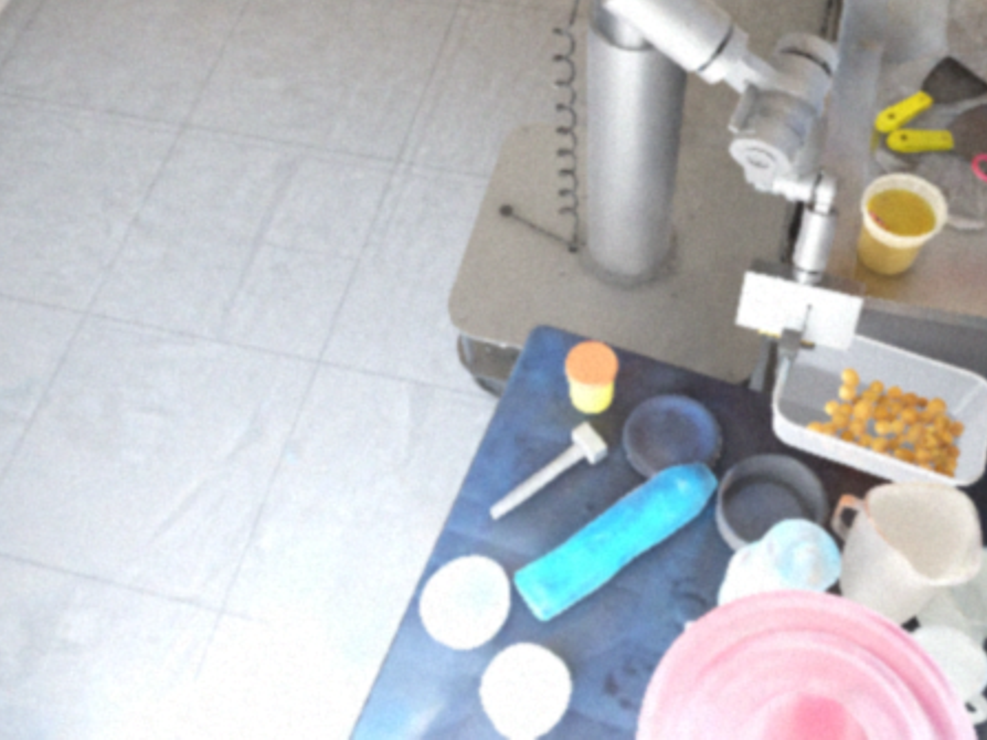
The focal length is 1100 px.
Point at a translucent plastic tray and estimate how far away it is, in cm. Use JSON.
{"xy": [822, 381], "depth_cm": 159.1}
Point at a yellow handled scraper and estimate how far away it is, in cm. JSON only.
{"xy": [954, 80], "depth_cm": 169.7}
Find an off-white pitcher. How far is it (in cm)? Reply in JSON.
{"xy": [890, 564], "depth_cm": 129.6}
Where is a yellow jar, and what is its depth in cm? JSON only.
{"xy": [601, 363], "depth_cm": 157.0}
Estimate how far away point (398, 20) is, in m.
3.055
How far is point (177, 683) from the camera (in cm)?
219.1
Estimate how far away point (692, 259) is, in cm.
212.6
